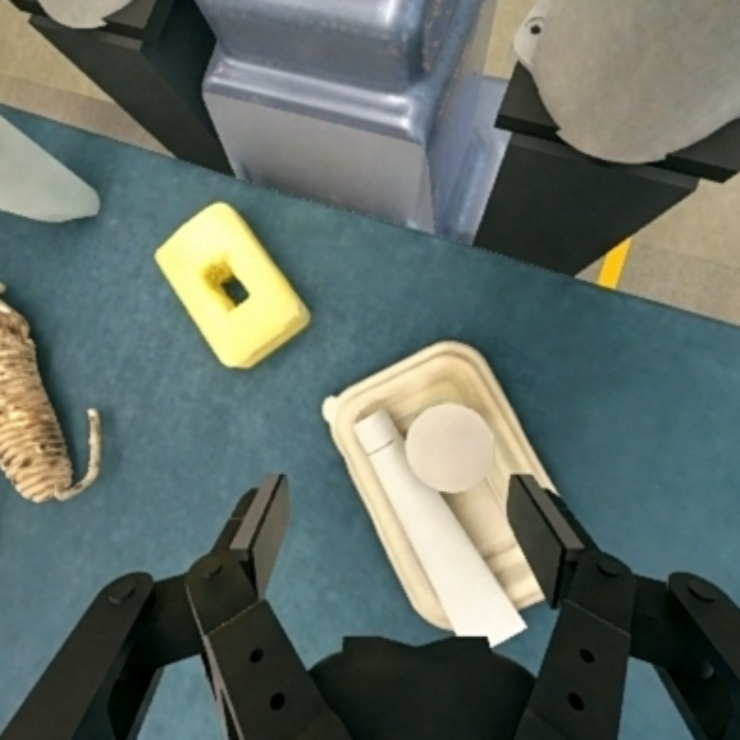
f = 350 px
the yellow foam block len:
11.5 centimetres
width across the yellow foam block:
7.5 centimetres
